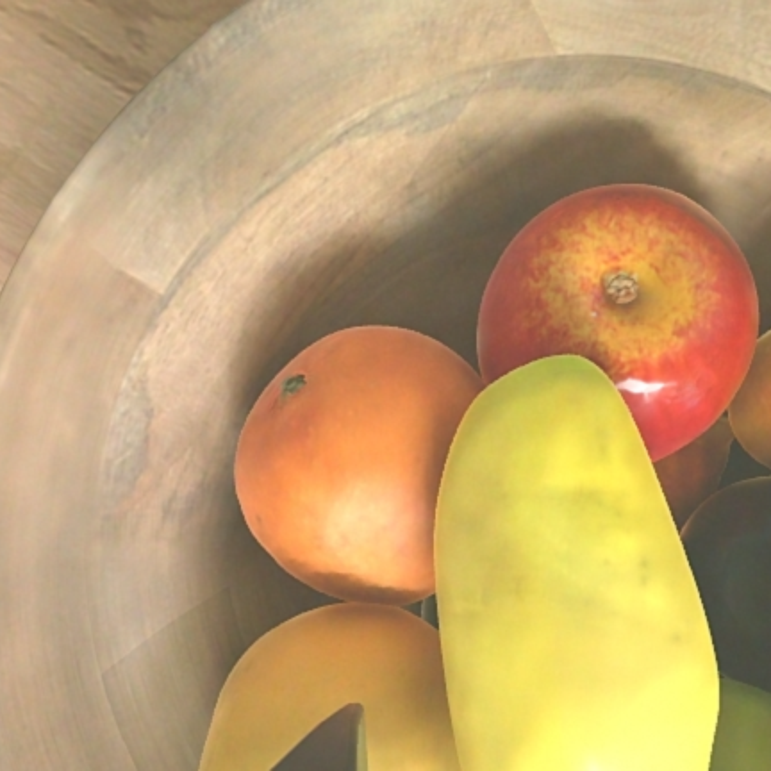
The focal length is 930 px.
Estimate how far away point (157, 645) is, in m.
0.259
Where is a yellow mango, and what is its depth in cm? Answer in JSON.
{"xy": [588, 684], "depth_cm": 17.9}
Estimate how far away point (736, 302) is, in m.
0.230
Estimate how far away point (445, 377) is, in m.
0.239
